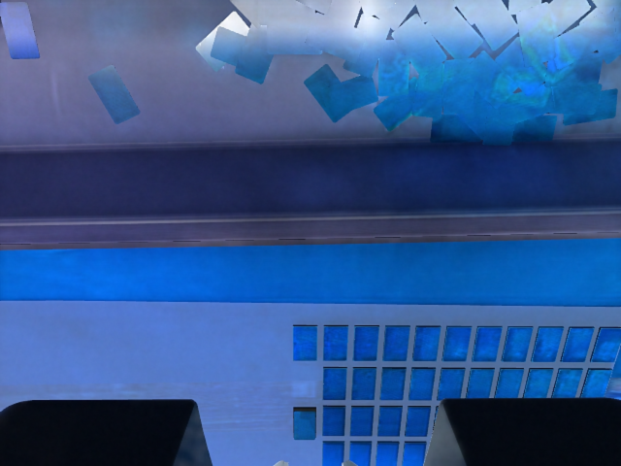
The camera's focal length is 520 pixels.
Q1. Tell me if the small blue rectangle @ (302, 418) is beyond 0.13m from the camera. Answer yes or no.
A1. Yes.

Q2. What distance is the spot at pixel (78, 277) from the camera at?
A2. 0.153m.

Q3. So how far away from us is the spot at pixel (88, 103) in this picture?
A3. 0.134m.

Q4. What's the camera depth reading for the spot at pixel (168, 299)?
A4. 0.157m.

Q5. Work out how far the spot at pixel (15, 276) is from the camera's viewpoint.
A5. 0.153m.

